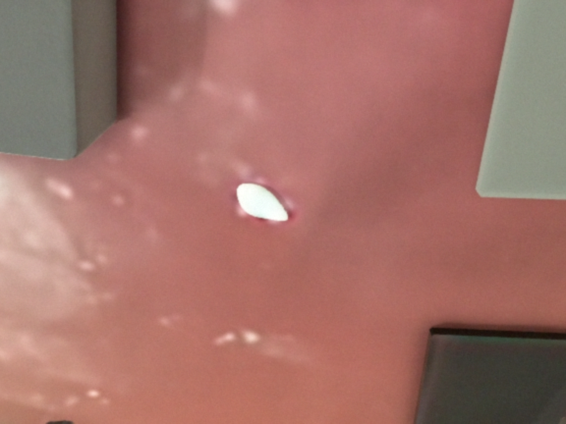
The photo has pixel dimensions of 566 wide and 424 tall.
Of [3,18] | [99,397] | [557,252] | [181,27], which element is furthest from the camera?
[99,397]

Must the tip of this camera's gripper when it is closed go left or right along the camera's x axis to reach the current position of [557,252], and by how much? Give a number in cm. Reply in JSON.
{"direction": "right", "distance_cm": 6.6}

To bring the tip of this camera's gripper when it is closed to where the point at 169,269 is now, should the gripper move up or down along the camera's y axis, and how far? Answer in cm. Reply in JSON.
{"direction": "up", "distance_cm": 2.8}

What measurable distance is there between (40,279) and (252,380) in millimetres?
68

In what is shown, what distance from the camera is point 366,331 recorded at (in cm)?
14.9

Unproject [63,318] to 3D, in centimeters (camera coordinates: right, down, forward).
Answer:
(-6.4, 3.1, 15.2)

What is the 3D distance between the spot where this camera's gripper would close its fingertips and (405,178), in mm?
63

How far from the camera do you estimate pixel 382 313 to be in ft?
0.478

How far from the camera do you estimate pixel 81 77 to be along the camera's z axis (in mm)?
98

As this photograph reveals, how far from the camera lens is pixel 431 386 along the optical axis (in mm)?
153

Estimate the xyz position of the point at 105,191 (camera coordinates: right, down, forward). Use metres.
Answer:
(-0.045, -0.005, 0.132)

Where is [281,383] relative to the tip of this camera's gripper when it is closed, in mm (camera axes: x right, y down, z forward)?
(-7, 10, 61)

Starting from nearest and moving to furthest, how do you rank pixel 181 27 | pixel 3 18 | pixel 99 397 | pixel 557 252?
pixel 3 18
pixel 181 27
pixel 557 252
pixel 99 397

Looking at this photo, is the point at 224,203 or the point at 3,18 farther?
the point at 224,203

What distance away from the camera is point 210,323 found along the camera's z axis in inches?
5.92

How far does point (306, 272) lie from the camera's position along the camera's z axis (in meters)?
0.141

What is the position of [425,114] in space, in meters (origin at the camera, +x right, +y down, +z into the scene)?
(0.033, -0.023, 0.118)

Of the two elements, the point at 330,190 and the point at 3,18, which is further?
the point at 330,190

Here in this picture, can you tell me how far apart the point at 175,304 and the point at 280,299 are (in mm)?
30

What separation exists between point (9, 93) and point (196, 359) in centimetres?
9.3

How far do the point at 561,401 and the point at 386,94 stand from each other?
110 millimetres

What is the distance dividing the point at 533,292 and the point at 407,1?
8.5 centimetres

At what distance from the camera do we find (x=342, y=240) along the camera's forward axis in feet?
0.444

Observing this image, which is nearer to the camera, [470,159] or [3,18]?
[3,18]

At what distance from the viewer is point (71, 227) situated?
13.7 cm

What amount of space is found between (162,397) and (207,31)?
0.371 ft

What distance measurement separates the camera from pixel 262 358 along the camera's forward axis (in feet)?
0.511
